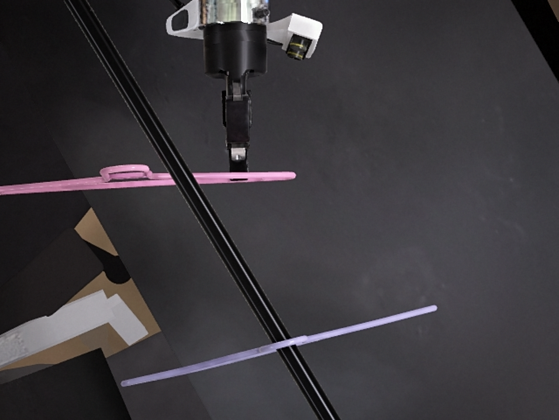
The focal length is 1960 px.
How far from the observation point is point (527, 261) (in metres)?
2.932

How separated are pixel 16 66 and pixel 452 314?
75.0cm

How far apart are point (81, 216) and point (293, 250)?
48.3 cm

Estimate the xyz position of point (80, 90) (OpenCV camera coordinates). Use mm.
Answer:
(-297, -178, 2928)

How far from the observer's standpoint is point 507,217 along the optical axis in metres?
2.936

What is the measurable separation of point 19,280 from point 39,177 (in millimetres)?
289

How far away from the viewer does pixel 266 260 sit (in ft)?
9.572

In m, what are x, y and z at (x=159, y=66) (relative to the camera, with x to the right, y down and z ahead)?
(-0.180, -0.215, 2.936)

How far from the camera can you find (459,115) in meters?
2.946

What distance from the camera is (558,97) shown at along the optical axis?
9.691 ft

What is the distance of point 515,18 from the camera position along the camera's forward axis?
2.961 metres

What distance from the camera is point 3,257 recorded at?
322.2cm

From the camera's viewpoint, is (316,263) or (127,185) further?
(316,263)

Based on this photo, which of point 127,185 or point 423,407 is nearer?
point 127,185

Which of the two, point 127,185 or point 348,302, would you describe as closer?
point 127,185

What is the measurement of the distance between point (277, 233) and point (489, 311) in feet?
1.108

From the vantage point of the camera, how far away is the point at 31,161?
10.617ft
